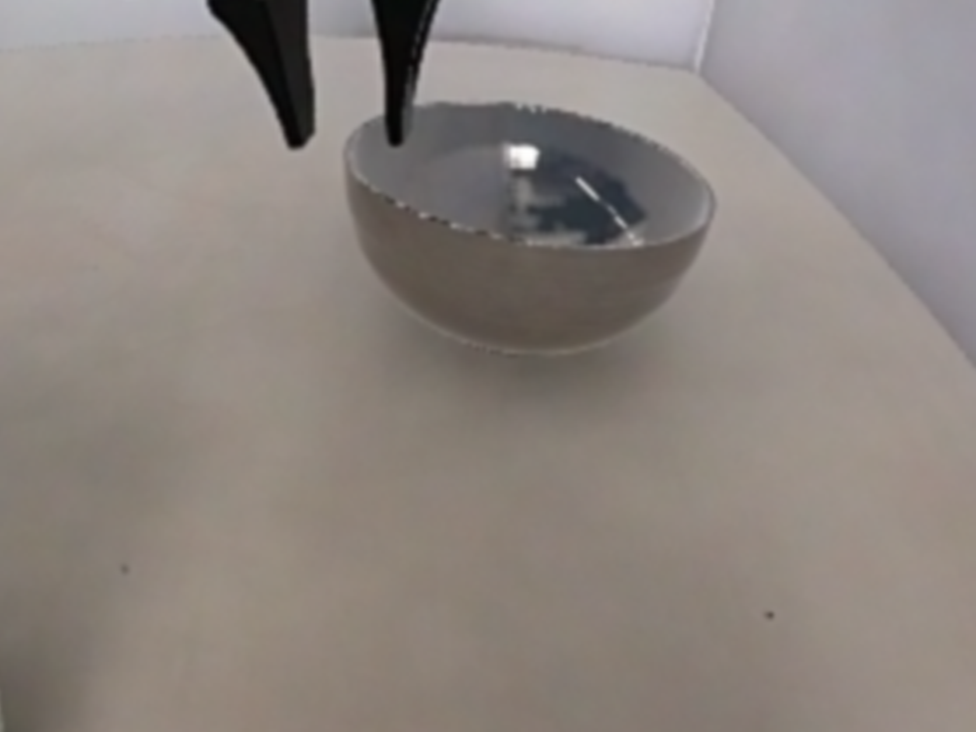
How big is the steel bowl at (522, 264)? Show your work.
Actual size ≈ 12.3 cm
Edge pixels: (354, 229), (710, 229)
Size in the image = 710 - 354 = 356 px
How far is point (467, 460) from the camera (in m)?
0.271
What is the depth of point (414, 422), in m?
0.283
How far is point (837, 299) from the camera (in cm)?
38.5
